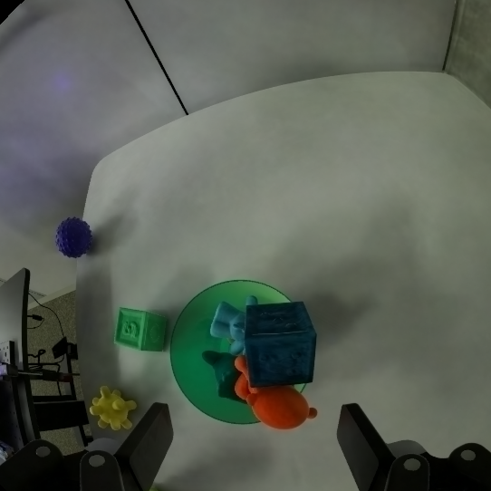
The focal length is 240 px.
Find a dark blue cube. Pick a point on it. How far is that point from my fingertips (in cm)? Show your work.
Where the fingertips would meet: at (255, 416), depth ≈ 9.0 cm
Dark blue cube: at (274, 357), depth ≈ 17.2 cm
Forward = object depth - fingertip depth = 17.2 - 9.0 = 8.2 cm
Right of the fingertips ≈ 1.3 cm
Down from the fingertips ≈ 0.7 cm
Total distance = sqrt(forward^2 + right^2 + down^2) = sqrt(8.2^2 + 1.3^2 + 0.7^2) = 8.3 cm
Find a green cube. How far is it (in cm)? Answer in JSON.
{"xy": [127, 334], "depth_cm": 28.3}
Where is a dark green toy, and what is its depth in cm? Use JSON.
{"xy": [223, 361], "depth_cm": 24.6}
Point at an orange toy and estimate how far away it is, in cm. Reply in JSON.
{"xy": [281, 409], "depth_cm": 15.5}
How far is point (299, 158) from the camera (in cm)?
40.5
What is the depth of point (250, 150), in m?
0.434
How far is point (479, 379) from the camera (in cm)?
20.8
